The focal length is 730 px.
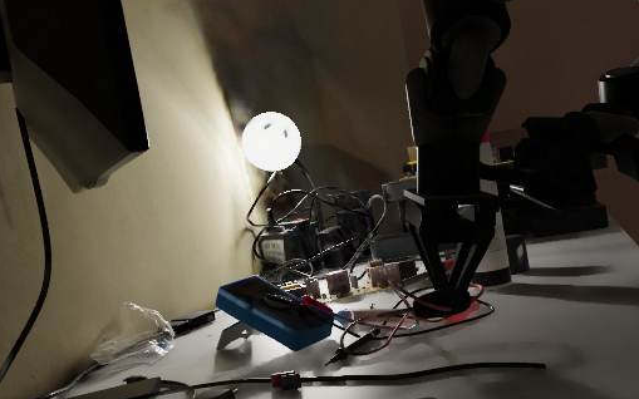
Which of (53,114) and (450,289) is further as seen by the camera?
(450,289)

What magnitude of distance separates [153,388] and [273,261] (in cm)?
67.4

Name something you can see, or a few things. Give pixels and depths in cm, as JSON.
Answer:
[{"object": "black screwdriver", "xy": [433, 296], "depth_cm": 65.2}, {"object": "blue multimeter", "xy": [296, 331], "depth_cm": 76.0}, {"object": "black power supply block", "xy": [283, 241], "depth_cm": 134.7}, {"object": "desk lamp", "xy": [266, 152], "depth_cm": 142.7}]

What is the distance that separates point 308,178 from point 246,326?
68.1cm

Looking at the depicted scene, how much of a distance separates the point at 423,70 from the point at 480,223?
0.456 ft

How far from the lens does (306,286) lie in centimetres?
110.1

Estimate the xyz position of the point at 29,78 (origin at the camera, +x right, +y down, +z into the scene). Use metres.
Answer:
(-0.176, -0.073, 0.462)

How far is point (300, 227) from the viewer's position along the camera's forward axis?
54.54 inches

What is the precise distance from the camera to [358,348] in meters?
0.729

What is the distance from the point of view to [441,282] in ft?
2.102

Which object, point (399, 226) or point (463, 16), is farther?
point (399, 226)

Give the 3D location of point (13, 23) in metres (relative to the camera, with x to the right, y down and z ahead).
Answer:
(-0.167, -0.096, 0.417)

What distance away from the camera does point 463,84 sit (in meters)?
0.578

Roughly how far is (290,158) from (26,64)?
3.388 feet

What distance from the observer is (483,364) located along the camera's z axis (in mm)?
584

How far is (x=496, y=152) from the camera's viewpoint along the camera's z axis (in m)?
1.369

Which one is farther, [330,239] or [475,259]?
[330,239]

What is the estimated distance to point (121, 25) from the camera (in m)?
0.370
